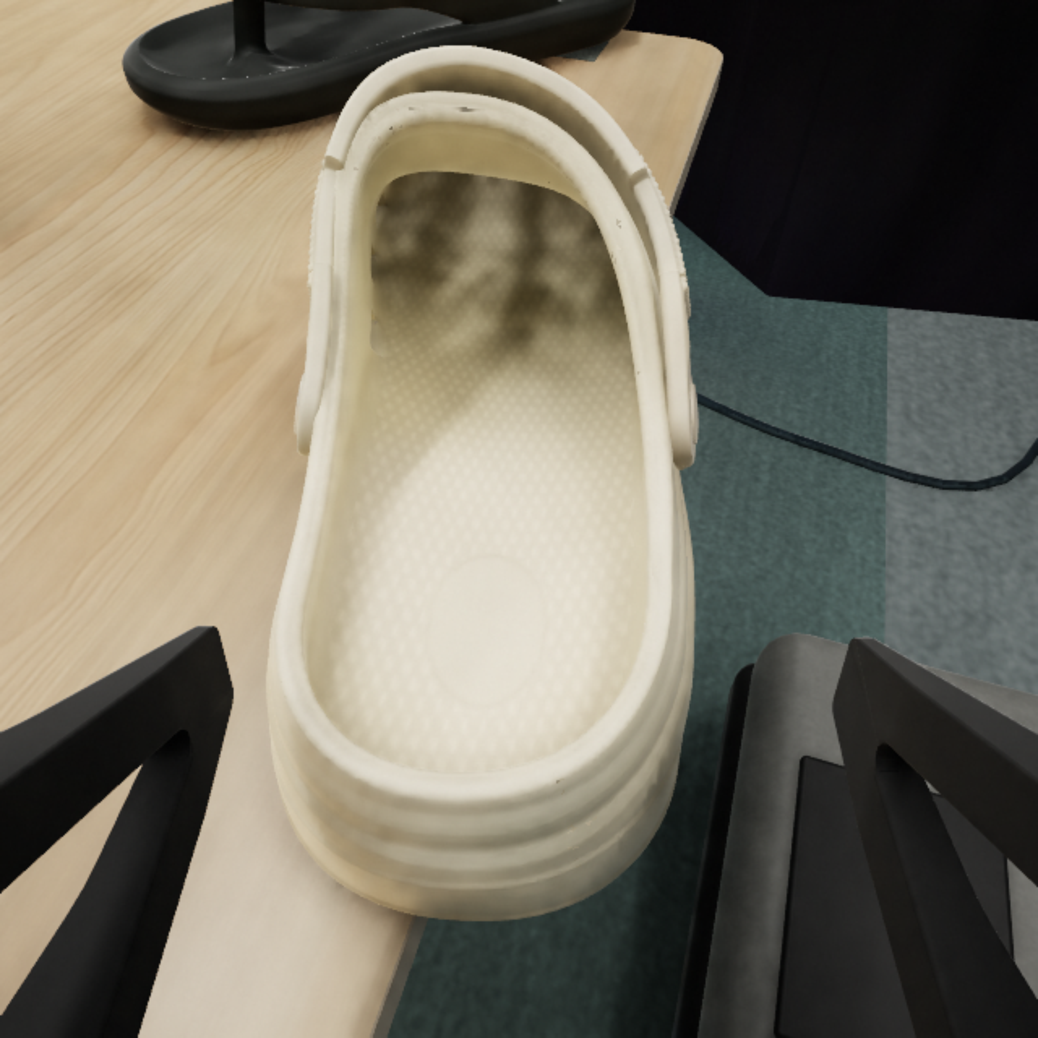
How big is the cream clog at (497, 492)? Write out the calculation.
Physical size ≈ 17.0 cm
Endpoints: (455, 919), (540, 65)
Size in pixels = √((540 - 455)² + (919 - 65)²) = 858 px
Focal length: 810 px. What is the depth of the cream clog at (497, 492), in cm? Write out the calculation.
Distance from the camera = focal length · physical size / size in pixels = 810 · 17.0 / 858 = 16.0 cm
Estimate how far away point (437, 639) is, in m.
0.166
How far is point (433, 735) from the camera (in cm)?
14.9
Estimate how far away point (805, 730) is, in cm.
65.2
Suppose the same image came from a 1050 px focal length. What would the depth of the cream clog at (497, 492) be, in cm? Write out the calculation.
Distance from the camera = focal length · physical size / size in pixels = 1050 · 17.0 / 858 = 20.8 cm
